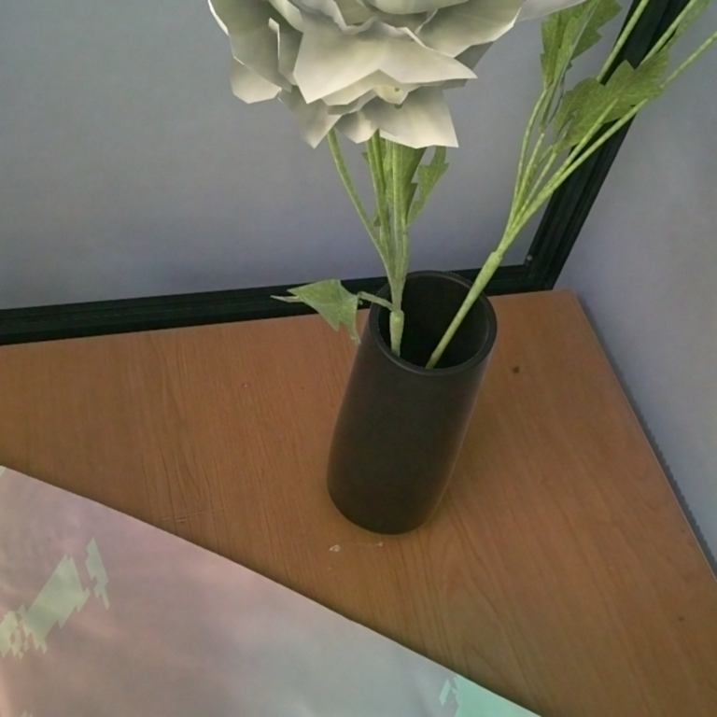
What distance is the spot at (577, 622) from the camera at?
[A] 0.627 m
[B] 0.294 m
[A]
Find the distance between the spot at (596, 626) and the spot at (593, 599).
0.021 m
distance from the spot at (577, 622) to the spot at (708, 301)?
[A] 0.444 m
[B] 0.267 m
[B]
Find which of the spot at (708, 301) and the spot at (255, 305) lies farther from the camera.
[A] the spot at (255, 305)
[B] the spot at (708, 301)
[A]
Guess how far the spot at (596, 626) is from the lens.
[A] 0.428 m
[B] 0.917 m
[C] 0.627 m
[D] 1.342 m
[C]
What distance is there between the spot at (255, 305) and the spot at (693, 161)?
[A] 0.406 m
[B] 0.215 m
[A]
